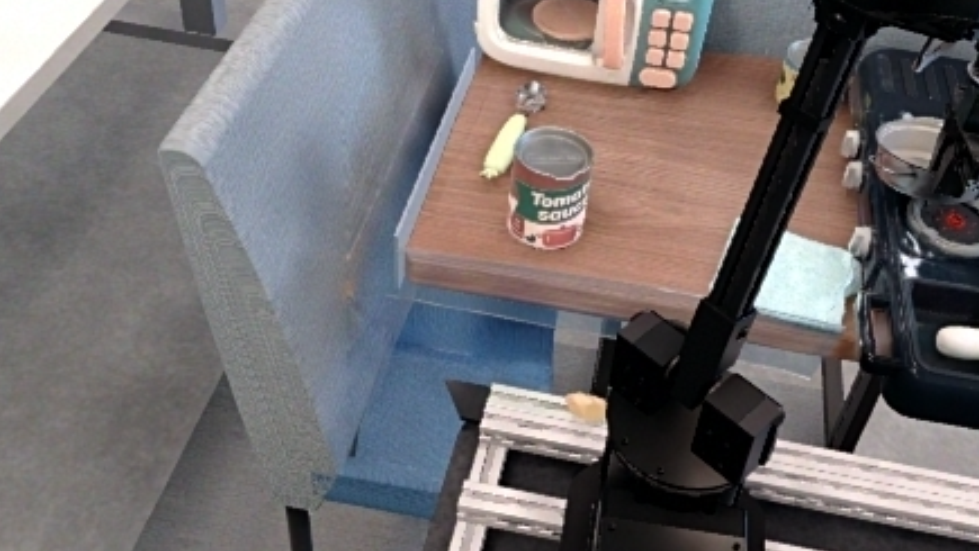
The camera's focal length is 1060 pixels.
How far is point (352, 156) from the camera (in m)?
0.956
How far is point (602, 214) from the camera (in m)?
0.944
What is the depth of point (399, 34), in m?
1.079
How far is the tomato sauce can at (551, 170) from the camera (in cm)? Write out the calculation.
Real size ~ 10.5 cm
Opposite edges: (544, 249), (556, 125)
Size in the image = sqrt((556 - 544)**2 + (249 - 125)**2) = 125 px
Distance from the camera = focal length * real size / size in the image = 1060 * 10.5 / 125 = 89.0 cm
